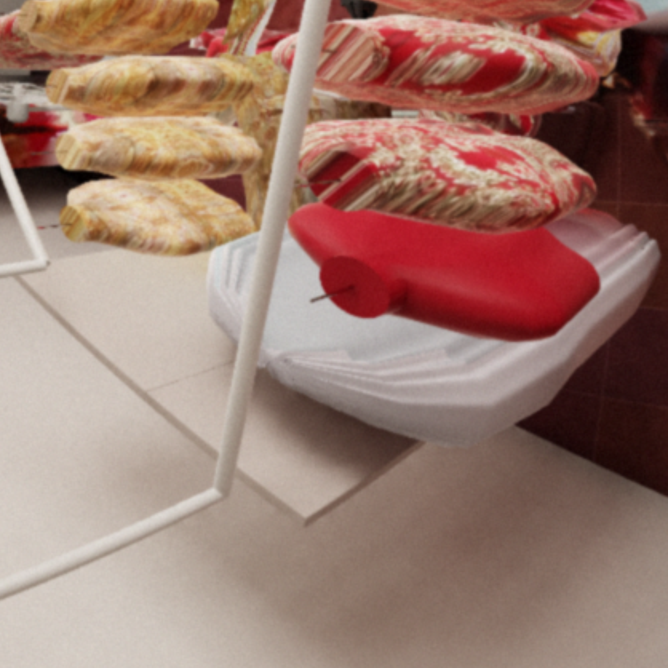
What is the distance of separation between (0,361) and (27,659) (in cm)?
142.3

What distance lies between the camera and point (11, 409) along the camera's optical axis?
220.3 cm

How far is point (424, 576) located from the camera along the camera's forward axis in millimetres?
1950

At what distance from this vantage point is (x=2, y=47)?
1406 mm

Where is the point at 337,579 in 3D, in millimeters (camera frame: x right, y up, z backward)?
(19, -756, -1885)

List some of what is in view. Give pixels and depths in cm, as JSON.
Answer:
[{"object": "hanging gown", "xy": [352, 59], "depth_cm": 69.5}]

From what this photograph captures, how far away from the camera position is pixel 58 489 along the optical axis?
193.2 centimetres

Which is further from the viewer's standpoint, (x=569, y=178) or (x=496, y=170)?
(x=569, y=178)

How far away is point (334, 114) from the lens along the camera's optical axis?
1512 millimetres

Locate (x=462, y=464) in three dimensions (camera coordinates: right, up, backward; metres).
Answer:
(0.508, -0.531, -2.516)

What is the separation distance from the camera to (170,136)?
3.756ft

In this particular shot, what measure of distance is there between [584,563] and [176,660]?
1368 millimetres

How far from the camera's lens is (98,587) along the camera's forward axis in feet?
5.401

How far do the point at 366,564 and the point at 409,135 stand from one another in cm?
152.0

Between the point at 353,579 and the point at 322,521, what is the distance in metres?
0.263

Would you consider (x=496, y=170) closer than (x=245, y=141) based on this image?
Yes

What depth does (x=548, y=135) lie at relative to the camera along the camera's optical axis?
213.4 centimetres

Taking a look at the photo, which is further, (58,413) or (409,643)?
(58,413)
